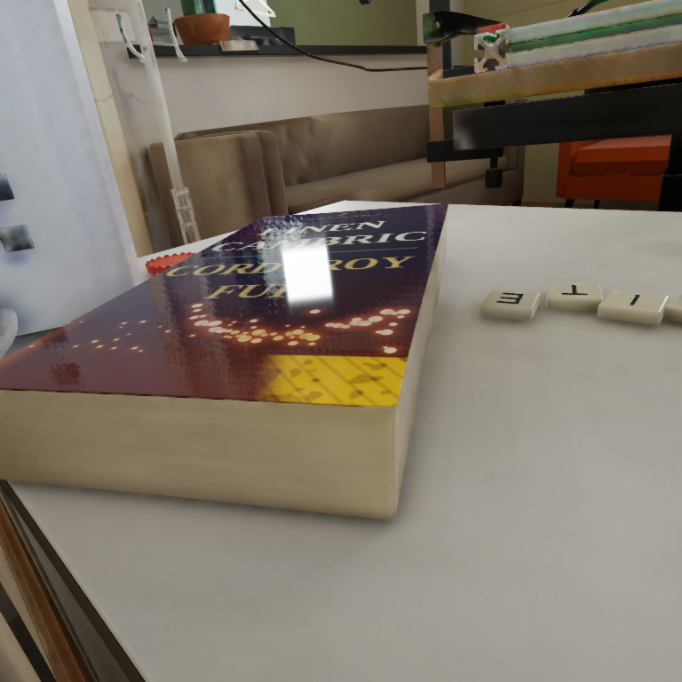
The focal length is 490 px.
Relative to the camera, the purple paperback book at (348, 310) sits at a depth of 13.0 centimetres.
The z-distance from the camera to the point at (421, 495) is 10.5 centimetres.
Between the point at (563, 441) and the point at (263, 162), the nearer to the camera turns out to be the point at (563, 441).
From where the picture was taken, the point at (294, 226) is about 24.4 centimetres away.
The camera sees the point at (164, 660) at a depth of 7.8 centimetres.
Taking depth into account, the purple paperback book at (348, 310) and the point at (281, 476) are 4.8 centimetres apart.
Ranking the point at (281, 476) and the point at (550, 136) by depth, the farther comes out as the point at (550, 136).
